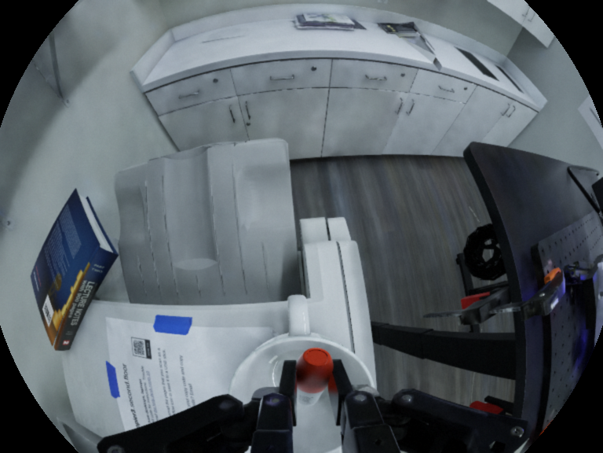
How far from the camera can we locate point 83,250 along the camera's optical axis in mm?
217

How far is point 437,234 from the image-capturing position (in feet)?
4.322

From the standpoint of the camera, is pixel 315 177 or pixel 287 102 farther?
pixel 315 177

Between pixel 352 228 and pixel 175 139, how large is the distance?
1.207 m

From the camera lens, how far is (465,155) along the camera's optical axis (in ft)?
0.672

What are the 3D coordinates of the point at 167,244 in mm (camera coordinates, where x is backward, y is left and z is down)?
(-321, 226, 30)

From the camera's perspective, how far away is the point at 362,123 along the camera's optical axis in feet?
3.789

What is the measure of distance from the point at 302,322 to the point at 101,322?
0.329 m

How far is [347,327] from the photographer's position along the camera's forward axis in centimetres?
23.5

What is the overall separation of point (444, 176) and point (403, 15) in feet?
4.190

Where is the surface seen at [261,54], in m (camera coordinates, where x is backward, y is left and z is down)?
(-0.706, 0.169, -0.716)

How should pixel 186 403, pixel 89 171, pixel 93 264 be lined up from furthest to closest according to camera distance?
pixel 89 171
pixel 93 264
pixel 186 403

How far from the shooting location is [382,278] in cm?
122.5

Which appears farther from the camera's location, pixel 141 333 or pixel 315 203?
pixel 315 203

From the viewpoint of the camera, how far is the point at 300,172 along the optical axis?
1.479m

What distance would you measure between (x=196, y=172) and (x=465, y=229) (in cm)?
173.3

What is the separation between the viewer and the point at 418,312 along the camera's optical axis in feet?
3.749
